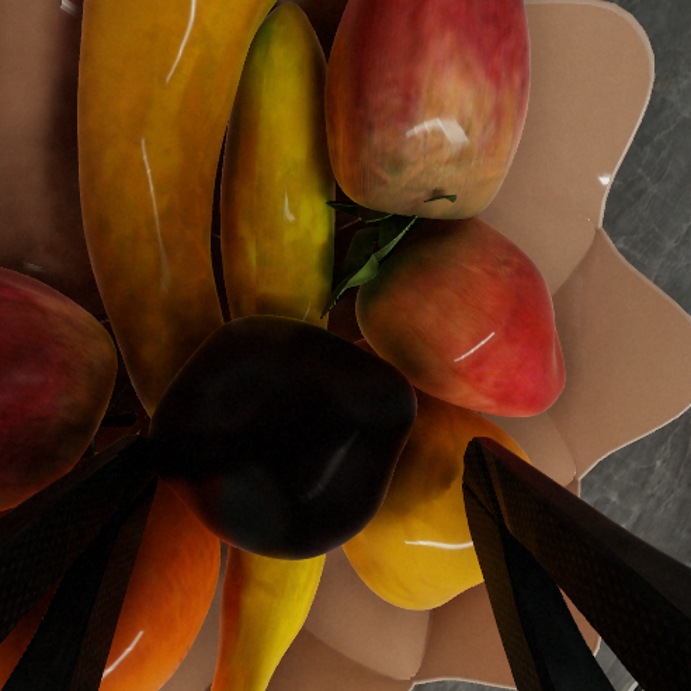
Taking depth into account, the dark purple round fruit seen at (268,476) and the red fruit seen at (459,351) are 53 mm apart.
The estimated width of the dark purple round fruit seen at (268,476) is 52 mm.
